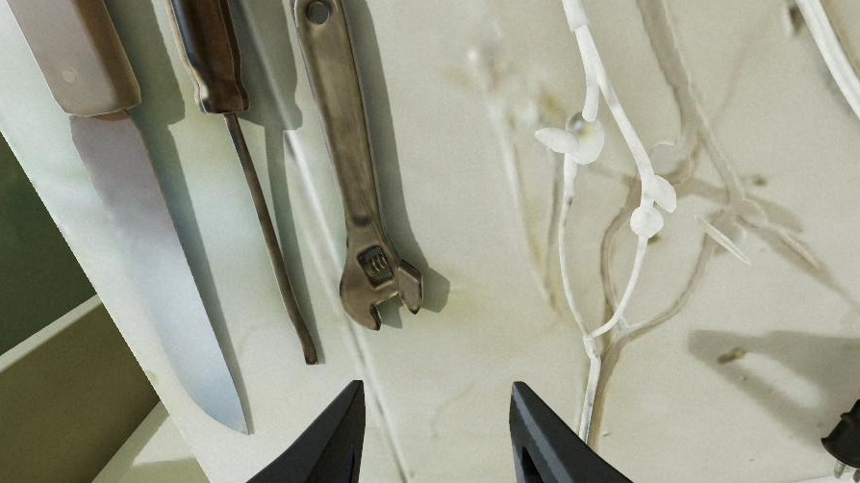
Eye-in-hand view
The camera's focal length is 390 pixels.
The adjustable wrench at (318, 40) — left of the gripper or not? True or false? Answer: True
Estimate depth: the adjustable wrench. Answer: Somewhere near 16.5 centimetres.
